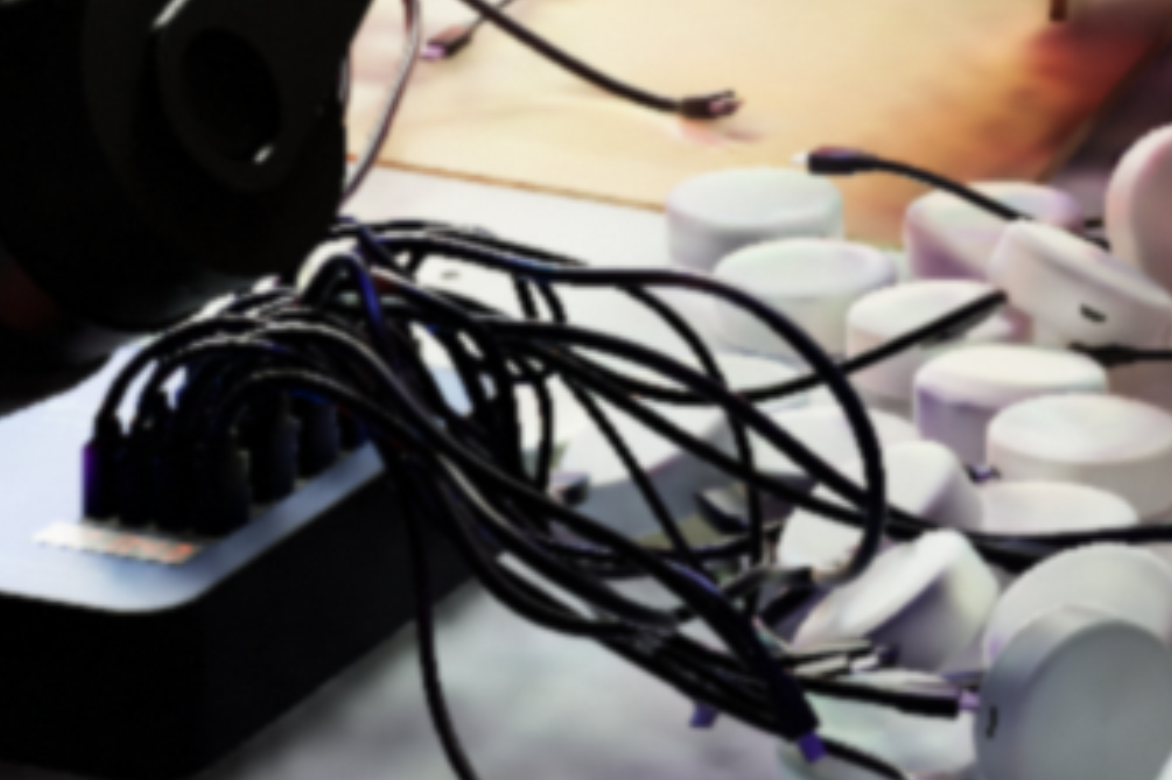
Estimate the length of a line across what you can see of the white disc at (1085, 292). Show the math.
True span ≈ 4.9 cm
Endpoints: (997, 248), (1164, 332)
Apparent span = √((1164 − 997)² + (332 − 248)²) = 187 px
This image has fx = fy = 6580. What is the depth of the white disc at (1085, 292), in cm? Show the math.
Distance from the camera = focal length × true span / apparent span = 6580 × 4.9 / 187 = 172.4 cm
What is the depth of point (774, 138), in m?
1.905
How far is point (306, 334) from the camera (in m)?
1.484
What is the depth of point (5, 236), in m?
1.145
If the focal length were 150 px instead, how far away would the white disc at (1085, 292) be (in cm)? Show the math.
Distance from the camera = focal length × true span / apparent span = 150 × 4.9 / 187 = 3.9 cm
